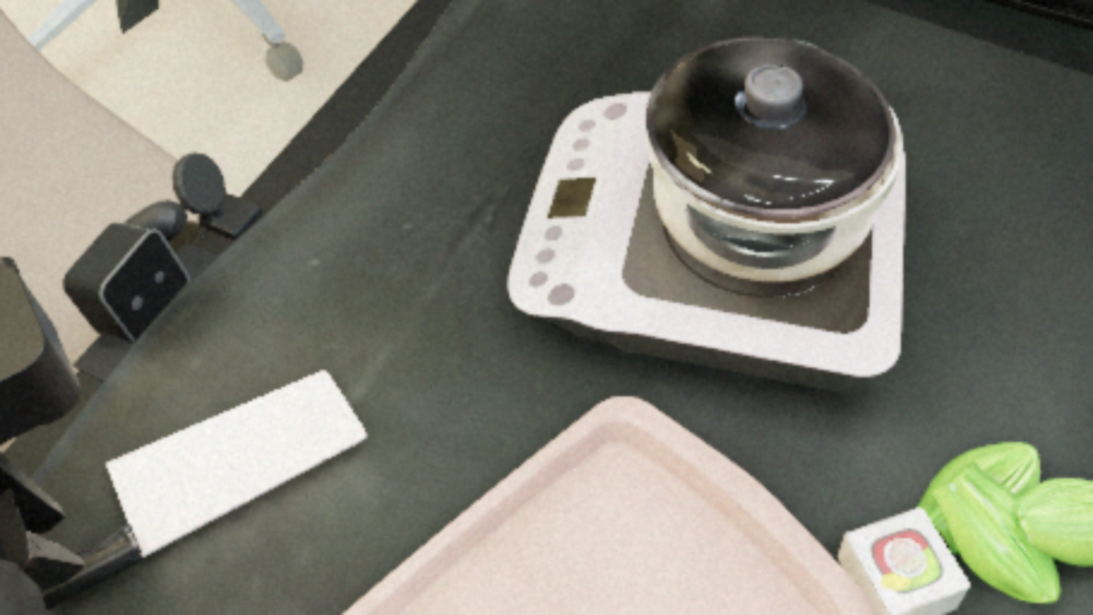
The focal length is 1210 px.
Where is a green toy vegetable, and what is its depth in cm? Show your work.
Pixel: (976, 512)
Edge pixels: (963, 561), (1020, 527)
Span in pixels = sqrt((1020 - 963)**2 + (561 - 527)**2) = 66 px
True span ~ 2.7 cm
Depth = focal length * true span / span in pixels = 1210 * 2.7 / 66 = 49.5 cm
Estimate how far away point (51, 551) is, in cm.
45.5
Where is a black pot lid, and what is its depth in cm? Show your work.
Pixel: (808, 157)
Edge pixels: (646, 128), (896, 128)
Span in pixels = 896 - 646 = 250 px
True span ~ 11.3 cm
Depth = focal length * true span / span in pixels = 1210 * 11.3 / 250 = 54.7 cm
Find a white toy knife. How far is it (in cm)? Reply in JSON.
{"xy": [212, 467], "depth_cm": 53.7}
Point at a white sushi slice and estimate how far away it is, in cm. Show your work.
Pixel: (880, 558)
Edge pixels: (866, 593), (944, 544)
Span in pixels = sqrt((944 - 866)**2 + (593 - 544)**2) = 92 px
True span ~ 3.8 cm
Depth = focal length * true span / span in pixels = 1210 * 3.8 / 92 = 50.0 cm
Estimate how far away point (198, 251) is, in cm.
62.9
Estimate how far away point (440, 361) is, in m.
0.581
